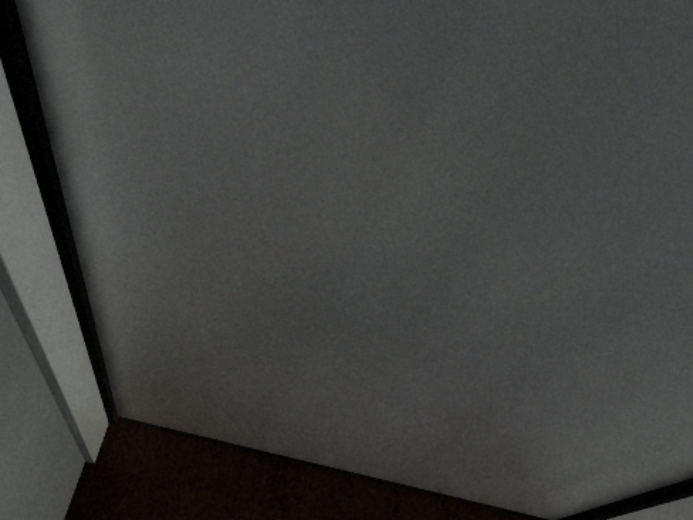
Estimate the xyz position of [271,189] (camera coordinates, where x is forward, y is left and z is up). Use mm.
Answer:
(433, 75, 64)

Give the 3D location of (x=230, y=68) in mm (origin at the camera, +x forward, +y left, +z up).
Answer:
(339, 90, 141)

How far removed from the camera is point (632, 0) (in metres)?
0.32

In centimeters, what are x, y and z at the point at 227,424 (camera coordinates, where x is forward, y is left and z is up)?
(90.1, 23.9, -30.8)

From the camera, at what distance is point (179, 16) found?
30.7 cm

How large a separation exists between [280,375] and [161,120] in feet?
1.50

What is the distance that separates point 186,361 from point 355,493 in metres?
0.50

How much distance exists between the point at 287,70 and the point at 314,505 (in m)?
0.88

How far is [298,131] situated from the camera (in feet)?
1.26

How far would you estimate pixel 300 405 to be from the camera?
2.632ft

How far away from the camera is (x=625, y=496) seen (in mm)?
961

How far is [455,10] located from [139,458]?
3.094ft

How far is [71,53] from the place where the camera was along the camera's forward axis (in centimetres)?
32.3

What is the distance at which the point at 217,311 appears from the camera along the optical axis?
0.60m

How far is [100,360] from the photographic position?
2.327 feet

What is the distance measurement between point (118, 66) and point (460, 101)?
253 millimetres

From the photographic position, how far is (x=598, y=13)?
324 millimetres
